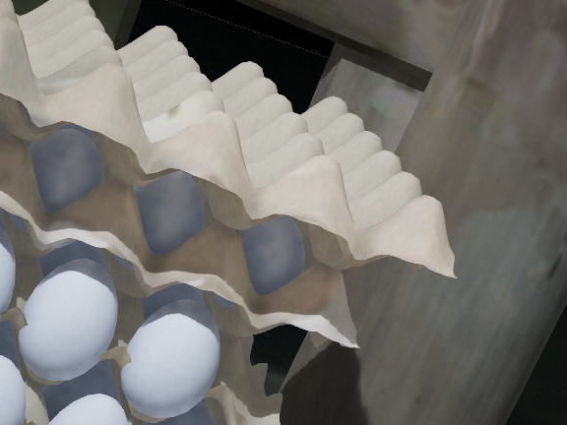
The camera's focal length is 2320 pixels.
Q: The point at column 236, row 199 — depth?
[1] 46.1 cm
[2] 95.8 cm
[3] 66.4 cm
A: 2
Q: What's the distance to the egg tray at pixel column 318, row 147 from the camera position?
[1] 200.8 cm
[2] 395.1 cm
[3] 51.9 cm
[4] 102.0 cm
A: 4
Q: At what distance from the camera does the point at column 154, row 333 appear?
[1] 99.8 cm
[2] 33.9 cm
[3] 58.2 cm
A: 1
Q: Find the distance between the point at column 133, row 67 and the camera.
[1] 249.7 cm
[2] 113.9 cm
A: 2
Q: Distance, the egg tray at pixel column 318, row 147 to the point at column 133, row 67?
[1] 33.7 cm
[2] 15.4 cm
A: 2
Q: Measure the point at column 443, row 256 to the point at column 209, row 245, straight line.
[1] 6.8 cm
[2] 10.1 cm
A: 2
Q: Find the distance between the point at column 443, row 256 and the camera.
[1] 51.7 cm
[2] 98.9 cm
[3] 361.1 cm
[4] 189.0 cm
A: 2
